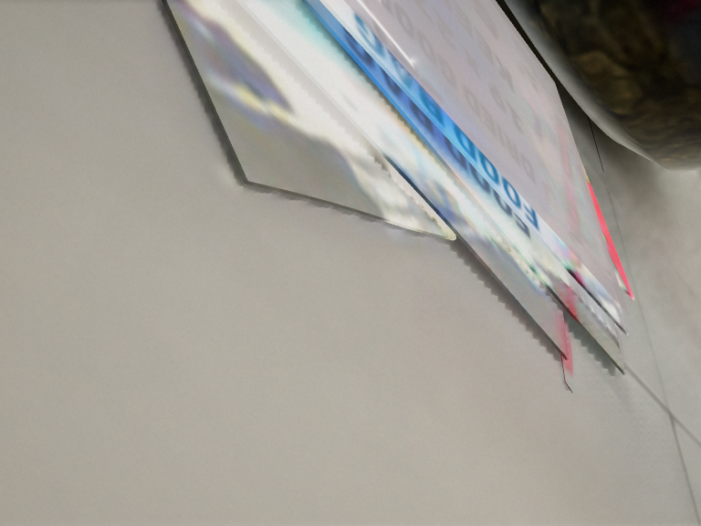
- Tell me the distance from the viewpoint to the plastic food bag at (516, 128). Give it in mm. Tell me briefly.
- The camera is 318 millimeters from the plastic food bag at (516, 128).
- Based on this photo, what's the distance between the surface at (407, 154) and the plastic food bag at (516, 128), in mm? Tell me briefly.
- Estimated: 95 millimeters.
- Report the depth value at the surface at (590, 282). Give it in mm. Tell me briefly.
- Its depth is about 328 millimeters.
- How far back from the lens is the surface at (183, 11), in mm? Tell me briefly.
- 179 millimeters, roughly.
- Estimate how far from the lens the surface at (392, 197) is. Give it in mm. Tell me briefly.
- It's about 226 millimeters away.
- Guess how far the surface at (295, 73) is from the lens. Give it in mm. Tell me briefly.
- Looks like 210 millimeters.
